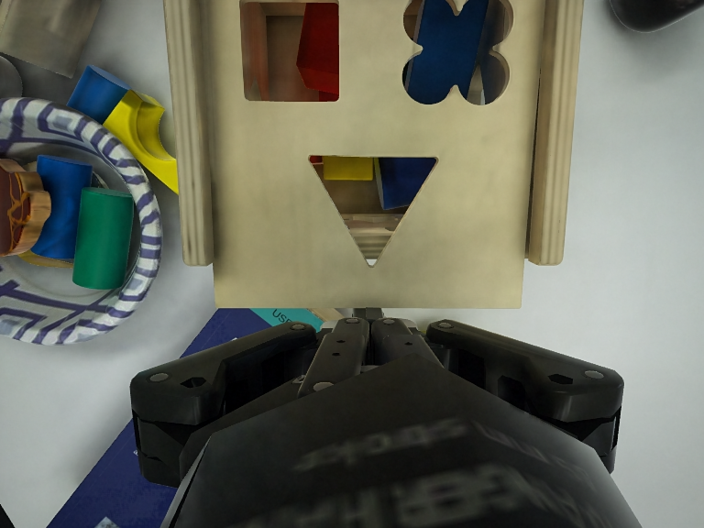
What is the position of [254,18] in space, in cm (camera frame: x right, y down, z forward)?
(-5.3, -13.3, 23.5)

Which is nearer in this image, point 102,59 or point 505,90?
point 505,90

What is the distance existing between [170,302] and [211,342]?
0.06 meters

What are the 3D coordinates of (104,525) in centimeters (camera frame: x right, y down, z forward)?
(-16.8, 17.7, 29.3)

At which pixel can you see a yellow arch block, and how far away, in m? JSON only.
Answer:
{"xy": [145, 119], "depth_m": 0.267}

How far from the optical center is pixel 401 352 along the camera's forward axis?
116 millimetres

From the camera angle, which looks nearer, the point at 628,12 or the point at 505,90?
the point at 505,90

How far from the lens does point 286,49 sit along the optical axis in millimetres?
269

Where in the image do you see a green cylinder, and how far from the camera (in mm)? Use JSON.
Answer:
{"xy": [105, 255], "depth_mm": 269}

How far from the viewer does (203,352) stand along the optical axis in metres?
0.12

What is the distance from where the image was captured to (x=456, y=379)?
0.06m

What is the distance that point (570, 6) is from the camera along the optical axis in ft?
0.47

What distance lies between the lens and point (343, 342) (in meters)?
0.12

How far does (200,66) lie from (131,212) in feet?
0.51

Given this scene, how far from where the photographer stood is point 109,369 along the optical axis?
1.046 ft

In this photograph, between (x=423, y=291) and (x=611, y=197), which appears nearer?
(x=423, y=291)

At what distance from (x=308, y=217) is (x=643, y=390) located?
11.75 inches

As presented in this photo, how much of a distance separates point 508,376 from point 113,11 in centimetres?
31.2

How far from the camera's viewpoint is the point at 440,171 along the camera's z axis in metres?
0.16
